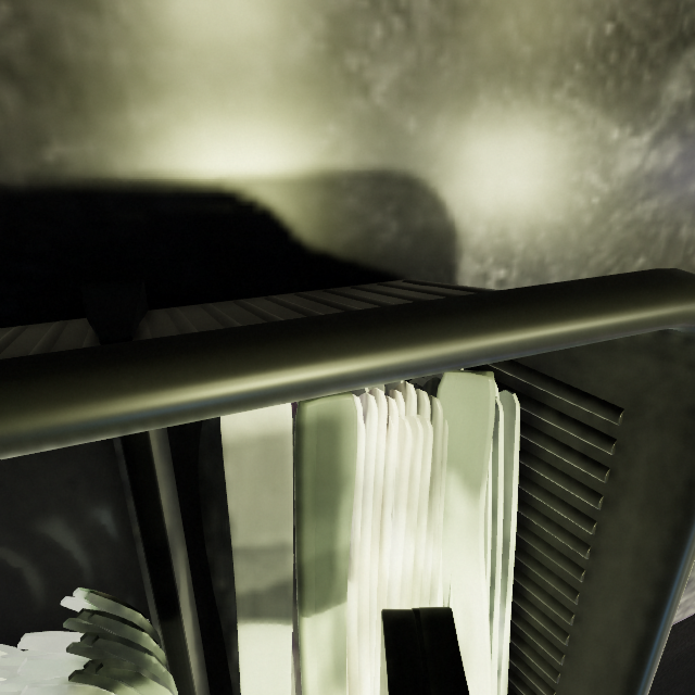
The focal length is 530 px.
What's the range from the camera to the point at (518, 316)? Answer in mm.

63 millimeters

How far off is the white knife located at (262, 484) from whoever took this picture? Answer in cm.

9.5 centimeters

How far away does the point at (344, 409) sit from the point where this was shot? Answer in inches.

3.9 inches

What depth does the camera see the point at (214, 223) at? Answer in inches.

4.5 inches

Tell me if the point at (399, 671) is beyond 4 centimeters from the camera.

Yes

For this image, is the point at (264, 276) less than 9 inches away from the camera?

Yes

